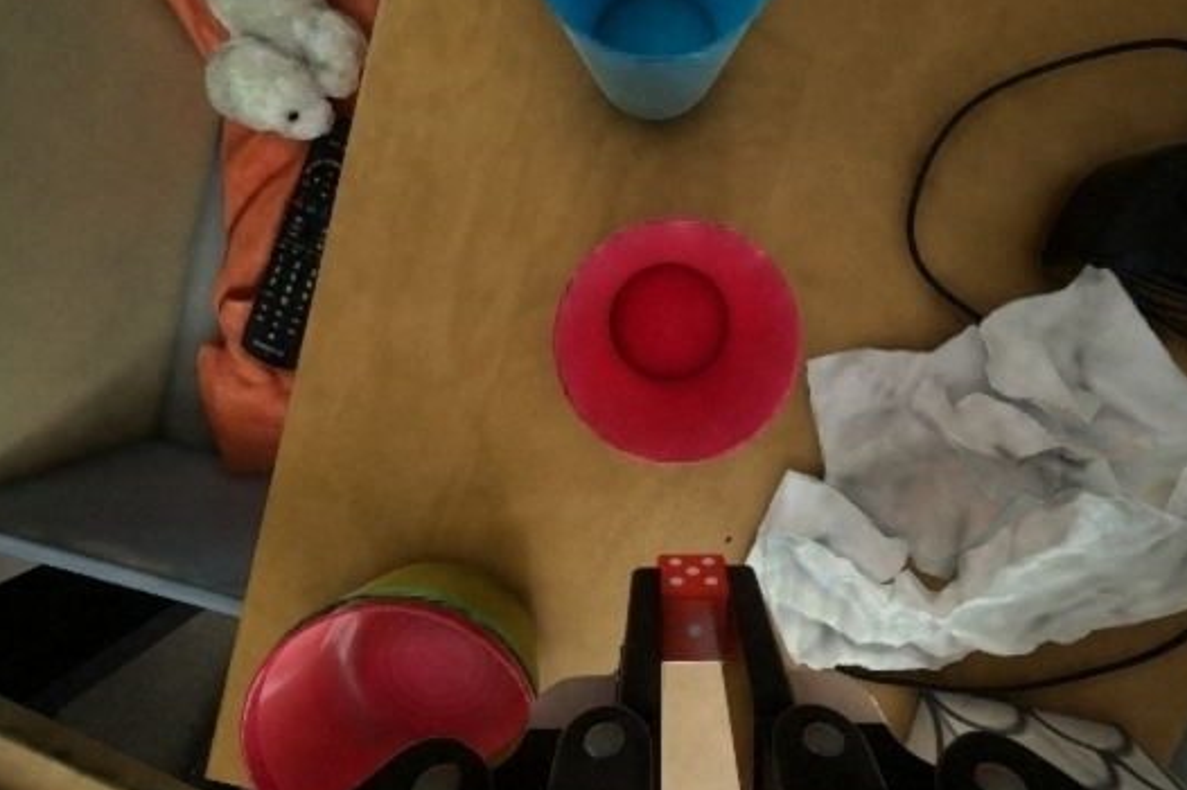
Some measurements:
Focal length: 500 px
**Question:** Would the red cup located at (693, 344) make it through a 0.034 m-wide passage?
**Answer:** no

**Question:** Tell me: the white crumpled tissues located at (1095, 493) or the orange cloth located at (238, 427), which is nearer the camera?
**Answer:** white crumpled tissues

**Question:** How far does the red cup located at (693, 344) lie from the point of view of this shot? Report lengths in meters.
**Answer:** 0.236

